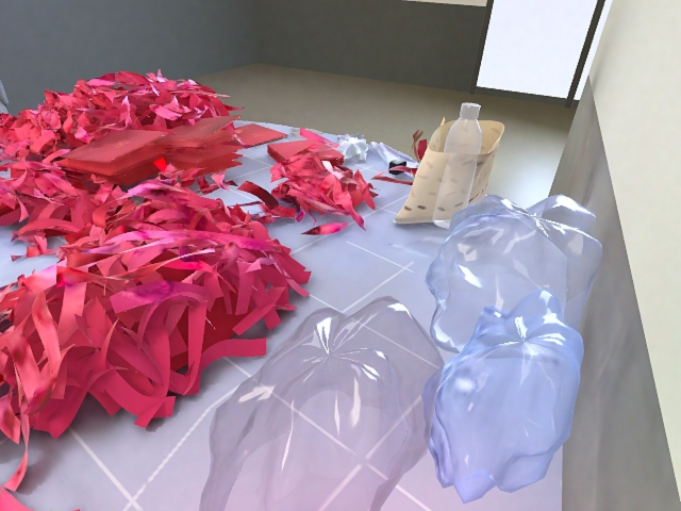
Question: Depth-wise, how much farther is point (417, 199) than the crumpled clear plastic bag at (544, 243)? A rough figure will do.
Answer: 0.29 m

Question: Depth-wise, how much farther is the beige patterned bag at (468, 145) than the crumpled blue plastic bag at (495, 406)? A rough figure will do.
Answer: 0.35 m

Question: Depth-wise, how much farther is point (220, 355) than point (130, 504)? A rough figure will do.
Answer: 0.12 m

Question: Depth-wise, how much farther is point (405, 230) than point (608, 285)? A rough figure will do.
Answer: 0.36 m

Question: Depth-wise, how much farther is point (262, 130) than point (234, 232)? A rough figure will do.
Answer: 0.64 m

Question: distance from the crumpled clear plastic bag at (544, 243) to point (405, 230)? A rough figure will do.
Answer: 0.33 m

